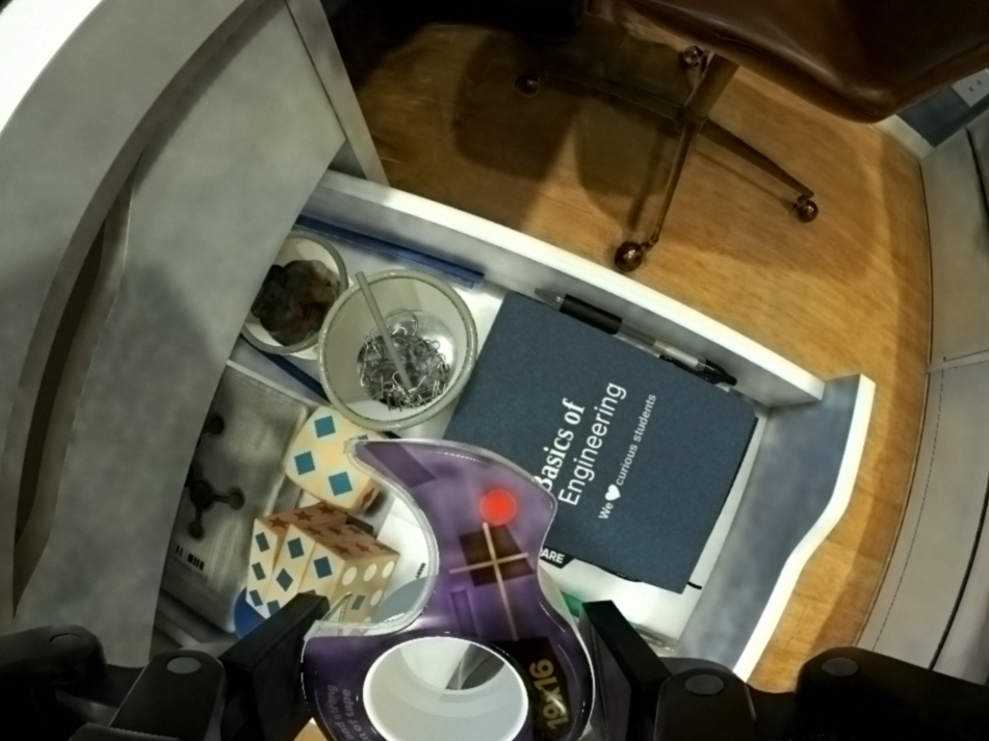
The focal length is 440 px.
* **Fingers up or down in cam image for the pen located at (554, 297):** Up.
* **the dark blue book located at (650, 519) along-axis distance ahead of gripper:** 15.7 centimetres.
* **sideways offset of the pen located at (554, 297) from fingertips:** 4.8 centimetres right.
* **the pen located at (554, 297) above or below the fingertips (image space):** Above.
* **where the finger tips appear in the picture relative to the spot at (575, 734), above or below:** Above.
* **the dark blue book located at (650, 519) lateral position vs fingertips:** 10.6 centimetres right.
